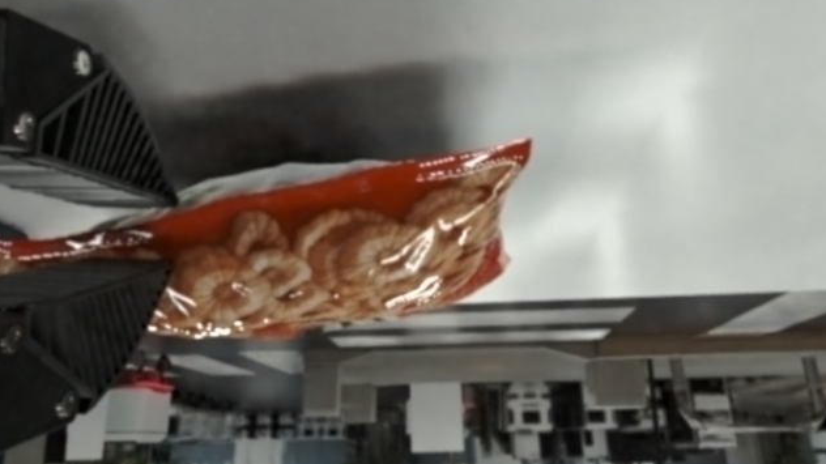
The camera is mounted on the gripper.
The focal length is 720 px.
fingertip closer (point [792, 170] or point [601, 265]): Point [792, 170]
